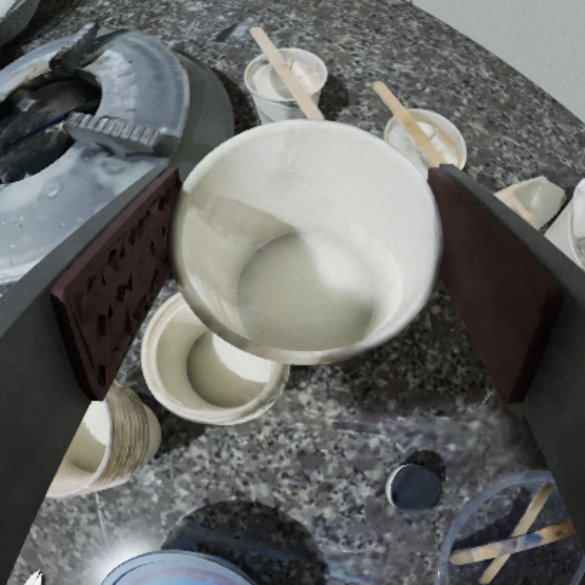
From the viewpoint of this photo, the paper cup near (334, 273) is 12.4 cm away.
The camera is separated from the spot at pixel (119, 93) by 22.1 cm.
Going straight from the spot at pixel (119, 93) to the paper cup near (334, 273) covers 19.2 cm.
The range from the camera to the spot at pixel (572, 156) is 28.4 cm.
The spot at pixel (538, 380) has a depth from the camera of 4.9 cm.
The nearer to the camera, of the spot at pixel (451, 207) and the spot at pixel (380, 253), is the spot at pixel (451, 207).
